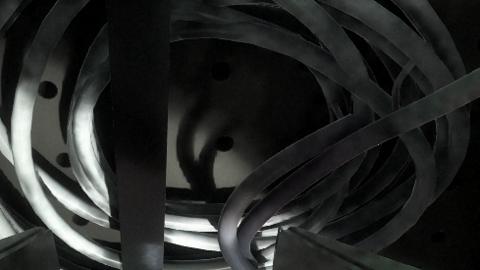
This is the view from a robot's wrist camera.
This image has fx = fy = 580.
<question>how far ahead along the gripper direction is the grey cable coil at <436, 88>
a. 51.6 centimeters
b. 6.1 centimeters
c. 25.4 centimeters
d. 12.5 centimeters</question>
<answer>b. 6.1 centimeters</answer>
<question>Operator check: the grey cable coil left or right of TCP?
a. left
b. right</question>
<answer>b. right</answer>
<question>Which way to the surface at <14, 148> from the tool tip, left or right?
a. left
b. right</question>
<answer>a. left</answer>
<question>Which way, and how far, should the hand shift sideways to be centered on the dark strap?</question>
<answer>Left 0.7 centimeters</answer>
